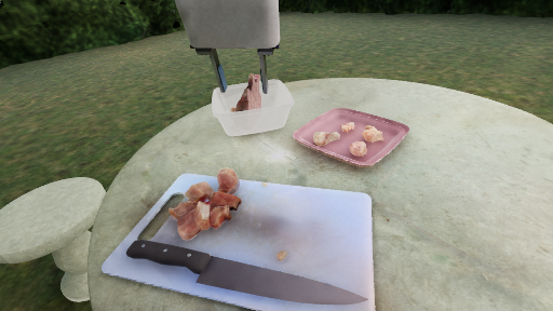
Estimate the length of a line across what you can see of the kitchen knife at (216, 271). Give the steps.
Physical size ≈ 25.2 cm
Edges: (127, 249), (349, 304)
Size in pixels = √((349 - 127)² + (304 - 249)²) = 229 px
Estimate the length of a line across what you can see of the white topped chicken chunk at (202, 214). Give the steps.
Physical size ≈ 3.7 cm
Edges: (201, 230), (203, 202)
Size in pixels = √((203 - 201)² + (230 - 202)²) = 28 px
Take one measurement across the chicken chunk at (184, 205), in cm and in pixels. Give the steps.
Physical size ≈ 3.5 cm
Edges: (171, 215), (193, 200)
Size in pixels = √((193 - 171)² + (215 - 200)²) = 27 px
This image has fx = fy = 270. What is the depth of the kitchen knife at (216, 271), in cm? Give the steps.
Distance from the camera = focal length · physical size / size in pixels = 270 · 25.2 / 229 = 29.7 cm
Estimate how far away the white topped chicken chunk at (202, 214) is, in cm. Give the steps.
Distance from the camera = focal length · physical size / size in pixels = 270 · 3.7 / 28 = 35.7 cm
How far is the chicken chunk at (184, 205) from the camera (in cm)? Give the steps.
Distance from the camera = focal length · physical size / size in pixels = 270 · 3.5 / 27 = 35.0 cm
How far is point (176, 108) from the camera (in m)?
2.149
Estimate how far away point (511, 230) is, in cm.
31.7
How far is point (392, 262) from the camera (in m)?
0.295
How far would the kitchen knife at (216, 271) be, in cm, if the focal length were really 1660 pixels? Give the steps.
Distance from the camera = focal length · physical size / size in pixels = 1660 · 25.2 / 229 = 182.7 cm
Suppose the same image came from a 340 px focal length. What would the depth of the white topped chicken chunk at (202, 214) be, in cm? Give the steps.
Distance from the camera = focal length · physical size / size in pixels = 340 · 3.7 / 28 = 44.9 cm
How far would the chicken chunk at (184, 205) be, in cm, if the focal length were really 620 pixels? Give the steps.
Distance from the camera = focal length · physical size / size in pixels = 620 · 3.5 / 27 = 80.4 cm
